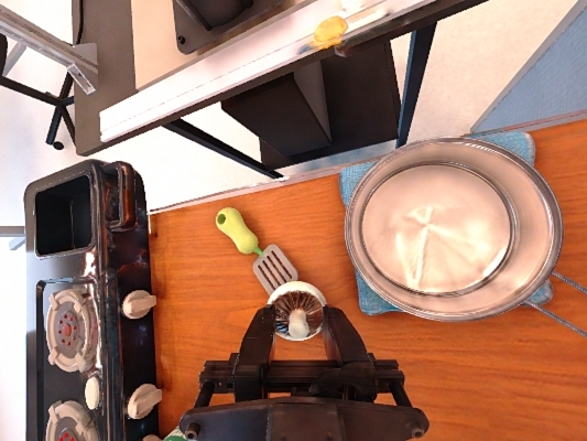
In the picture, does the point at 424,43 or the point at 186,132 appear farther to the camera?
the point at 186,132

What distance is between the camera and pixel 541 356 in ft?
0.437

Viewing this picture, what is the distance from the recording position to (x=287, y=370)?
0.112 meters

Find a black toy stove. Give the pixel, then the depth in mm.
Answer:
(76, 257), 230 mm

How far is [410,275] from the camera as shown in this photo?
0.490 ft

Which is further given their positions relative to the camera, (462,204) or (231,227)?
(231,227)

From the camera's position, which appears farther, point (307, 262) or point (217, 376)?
point (307, 262)

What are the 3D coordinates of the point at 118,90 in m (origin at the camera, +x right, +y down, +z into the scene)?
(-0.232, -0.171, 0.299)

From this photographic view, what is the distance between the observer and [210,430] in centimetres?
9.3

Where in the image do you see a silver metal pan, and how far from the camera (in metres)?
(468, 205), 0.139 metres

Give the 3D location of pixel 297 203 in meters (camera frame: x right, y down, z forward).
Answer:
(0.003, -0.014, 0.193)

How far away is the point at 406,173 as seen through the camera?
0.500 feet

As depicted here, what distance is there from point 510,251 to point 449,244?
0.095 ft

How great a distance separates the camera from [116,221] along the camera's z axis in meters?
0.219

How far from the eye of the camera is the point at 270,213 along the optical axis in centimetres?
20.2

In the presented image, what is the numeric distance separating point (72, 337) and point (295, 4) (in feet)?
1.227

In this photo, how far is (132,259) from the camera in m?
0.236

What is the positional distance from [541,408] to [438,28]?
1.086 m

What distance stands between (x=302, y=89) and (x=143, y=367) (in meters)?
0.511
